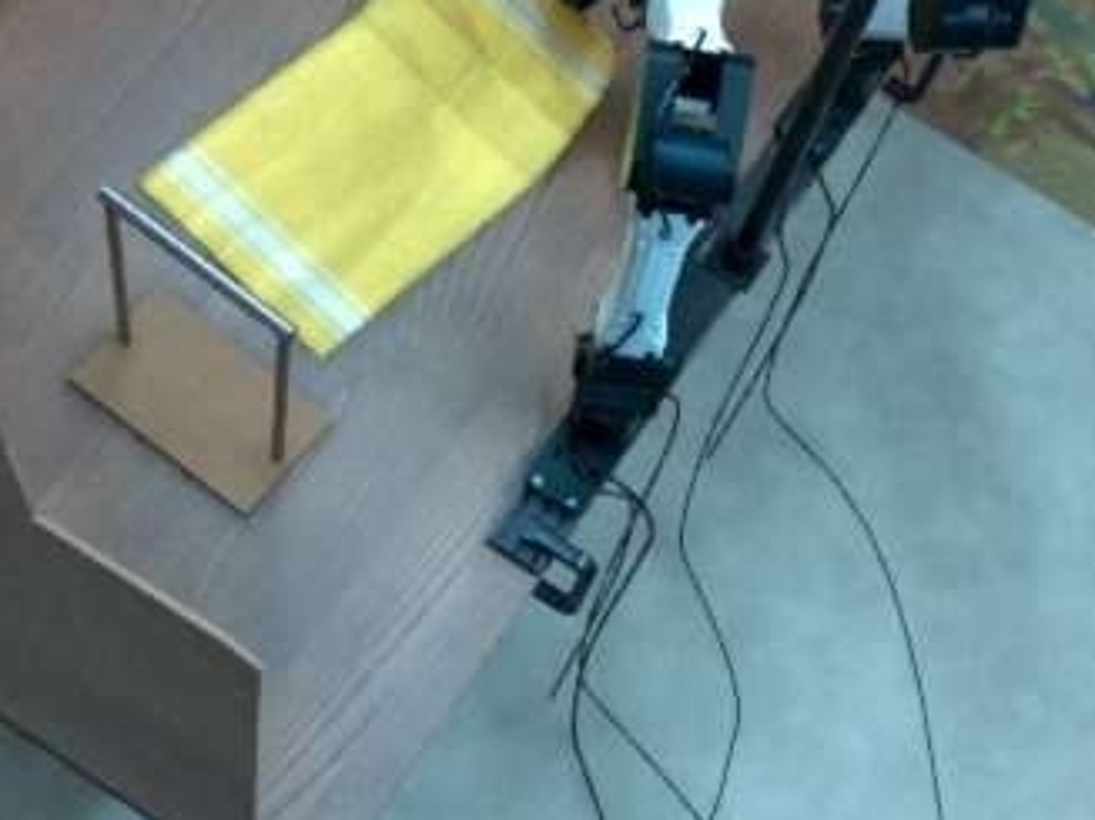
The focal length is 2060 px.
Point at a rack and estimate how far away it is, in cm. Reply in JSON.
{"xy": [236, 406], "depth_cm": 199.9}
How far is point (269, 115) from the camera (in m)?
2.133
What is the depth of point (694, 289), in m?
2.118
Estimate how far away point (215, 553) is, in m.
1.955
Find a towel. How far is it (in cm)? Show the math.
Pixel: (473, 112)
Endpoints: (314, 46), (488, 220)
Size in pixels = √((488 − 314)² + (220 − 46)²) = 246 px
True size ≈ 26.7 cm
Distance from the camera = focal length × true size / size in pixels = 2060 × 26.7 / 246 = 223.6 cm
